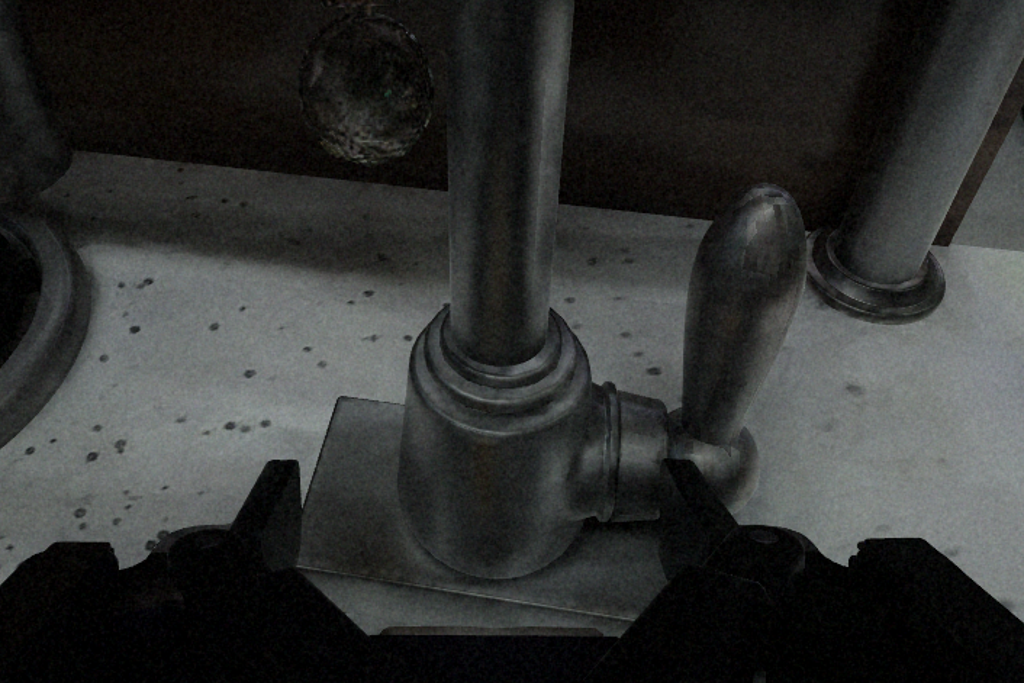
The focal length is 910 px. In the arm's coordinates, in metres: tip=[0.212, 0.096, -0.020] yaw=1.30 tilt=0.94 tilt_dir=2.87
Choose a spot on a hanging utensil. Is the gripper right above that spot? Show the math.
Hanging utensil: pixel (385, 73)
Going straight down, the gripper lands at: (477, 537)
Offset right in the image: about -0.026 m
Offset up in the image: about 0.104 m
Image right, in the arm's axes = (cos(yaw), sin(yaw)) = (cos(1.30), sin(1.30)) = (0.267, 0.964)
Image up, in the arm's axes = (-sin(yaw), cos(yaw)) = (-0.964, 0.267)
Move = offset right * image right + offset up * image up = -0.026 * (0.267, 0.964) + 0.104 * (-0.964, 0.267) = (-0.107, 0.003) m
New position = tip + move = (0.212, 0.096) + (-0.107, 0.003) = (0.105, 0.099) m
Length of the move = sqrt((-0.107)^2 + 0.003^2) = 0.107 m
Lined up (within 0.02 m)? 0.107 >= 0.02, so no
